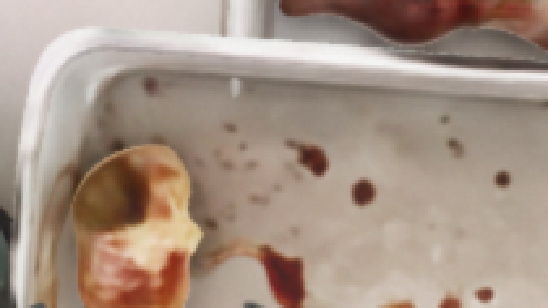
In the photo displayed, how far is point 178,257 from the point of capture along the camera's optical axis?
0.796 ft

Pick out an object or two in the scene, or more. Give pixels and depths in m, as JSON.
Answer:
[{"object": "croissant", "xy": [142, 191], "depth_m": 0.241}]

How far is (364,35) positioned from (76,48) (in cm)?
15.1

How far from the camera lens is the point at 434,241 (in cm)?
27.4

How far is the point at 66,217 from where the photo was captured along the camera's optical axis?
0.266 meters

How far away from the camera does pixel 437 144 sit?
27.1cm

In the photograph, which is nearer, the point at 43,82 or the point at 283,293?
the point at 43,82

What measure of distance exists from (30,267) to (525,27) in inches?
8.78

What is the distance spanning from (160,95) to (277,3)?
8.5 cm

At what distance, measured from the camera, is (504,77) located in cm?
22.7

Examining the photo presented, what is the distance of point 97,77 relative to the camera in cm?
25.2

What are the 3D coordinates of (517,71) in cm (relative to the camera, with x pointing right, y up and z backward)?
(7.1, 2.4, -22.6)

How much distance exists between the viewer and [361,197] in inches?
10.73

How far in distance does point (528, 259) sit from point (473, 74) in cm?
8.7

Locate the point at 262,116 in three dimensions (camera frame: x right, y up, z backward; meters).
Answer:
(-0.006, 0.014, -0.271)

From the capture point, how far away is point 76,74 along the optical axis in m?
0.234
